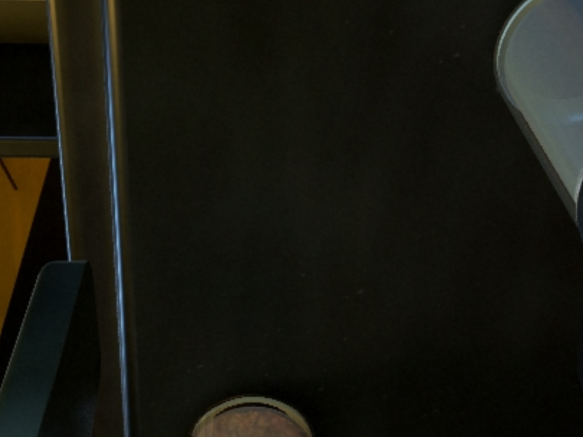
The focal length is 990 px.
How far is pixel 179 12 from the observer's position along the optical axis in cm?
25.5

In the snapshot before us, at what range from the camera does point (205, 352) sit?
0.32m

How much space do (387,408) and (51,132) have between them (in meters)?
0.31

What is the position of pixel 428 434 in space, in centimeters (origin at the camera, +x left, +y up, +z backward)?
(-4.7, -7.4, -34.0)

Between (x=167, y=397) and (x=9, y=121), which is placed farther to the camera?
(x=9, y=121)

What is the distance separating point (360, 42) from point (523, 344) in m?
0.12

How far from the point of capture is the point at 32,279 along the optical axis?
1.07 m

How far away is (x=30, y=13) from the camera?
66.7cm

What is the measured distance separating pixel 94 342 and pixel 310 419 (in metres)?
0.20

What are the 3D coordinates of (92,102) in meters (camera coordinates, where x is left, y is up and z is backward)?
(0.055, 0.032, -0.271)

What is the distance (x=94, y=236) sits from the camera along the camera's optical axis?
29.4 cm

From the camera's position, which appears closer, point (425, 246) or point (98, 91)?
point (98, 91)

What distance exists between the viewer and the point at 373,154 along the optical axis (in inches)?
11.04

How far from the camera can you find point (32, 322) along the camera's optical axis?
0.404ft

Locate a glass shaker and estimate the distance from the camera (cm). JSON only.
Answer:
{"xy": [554, 89], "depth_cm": 21.8}

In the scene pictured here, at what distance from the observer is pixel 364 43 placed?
0.861 ft

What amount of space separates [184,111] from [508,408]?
154 millimetres

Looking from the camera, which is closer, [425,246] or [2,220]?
[425,246]
